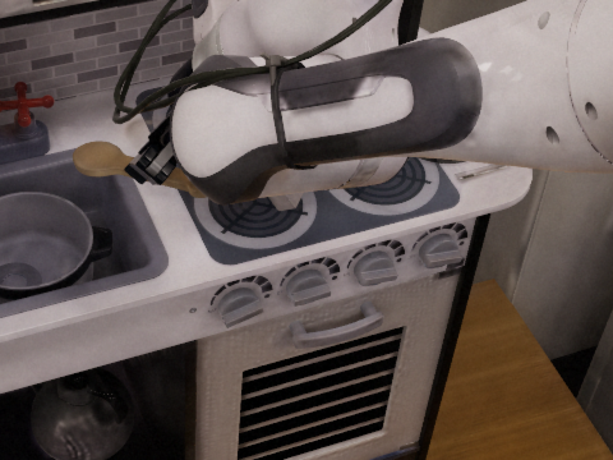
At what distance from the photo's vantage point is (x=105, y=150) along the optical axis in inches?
45.54

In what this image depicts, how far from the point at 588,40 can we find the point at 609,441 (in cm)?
131.2

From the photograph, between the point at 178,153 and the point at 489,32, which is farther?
the point at 178,153

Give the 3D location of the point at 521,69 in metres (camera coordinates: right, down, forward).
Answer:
(0.116, -0.087, 0.679)

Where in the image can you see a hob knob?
[300, 283]

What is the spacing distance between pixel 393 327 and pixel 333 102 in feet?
2.060

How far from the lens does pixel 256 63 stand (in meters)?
0.828

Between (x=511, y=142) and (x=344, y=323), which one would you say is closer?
(x=511, y=142)

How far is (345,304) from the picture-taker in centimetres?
127.4

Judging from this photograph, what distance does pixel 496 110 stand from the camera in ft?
2.259

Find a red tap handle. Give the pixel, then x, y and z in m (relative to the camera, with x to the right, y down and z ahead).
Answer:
(23,120), at (-0.265, -0.102, 1.168)

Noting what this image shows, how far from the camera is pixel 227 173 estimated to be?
810 millimetres

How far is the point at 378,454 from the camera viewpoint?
4.996 feet

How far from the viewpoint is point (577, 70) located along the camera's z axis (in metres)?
0.654

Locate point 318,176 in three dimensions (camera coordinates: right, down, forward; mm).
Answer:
(8, -36, 851)

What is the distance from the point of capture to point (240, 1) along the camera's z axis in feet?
3.067

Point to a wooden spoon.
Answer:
[111,160]

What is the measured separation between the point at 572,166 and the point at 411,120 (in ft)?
0.304

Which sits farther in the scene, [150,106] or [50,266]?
[50,266]

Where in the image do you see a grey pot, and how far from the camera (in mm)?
(44, 229), 1231 mm

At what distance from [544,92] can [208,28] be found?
35.8cm
